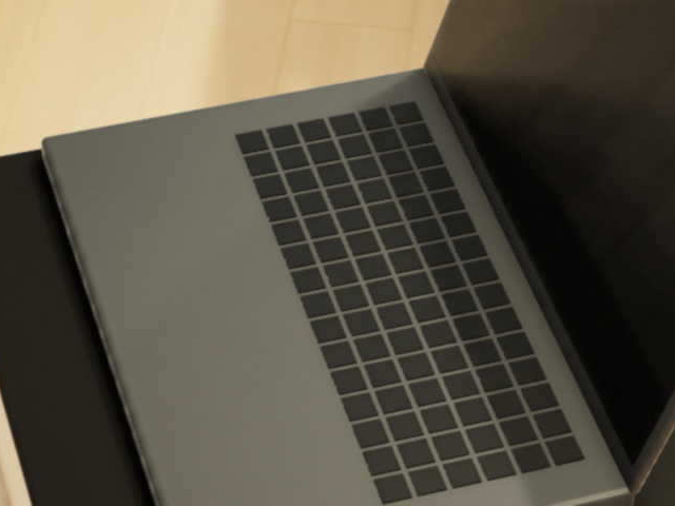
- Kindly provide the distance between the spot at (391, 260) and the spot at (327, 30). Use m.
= 1.5
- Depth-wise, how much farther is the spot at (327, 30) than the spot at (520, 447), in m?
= 1.5
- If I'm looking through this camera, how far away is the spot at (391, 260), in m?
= 1.4
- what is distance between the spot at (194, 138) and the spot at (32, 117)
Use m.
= 1.3
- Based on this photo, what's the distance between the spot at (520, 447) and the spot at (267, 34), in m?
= 1.6
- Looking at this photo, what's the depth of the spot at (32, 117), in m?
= 2.8
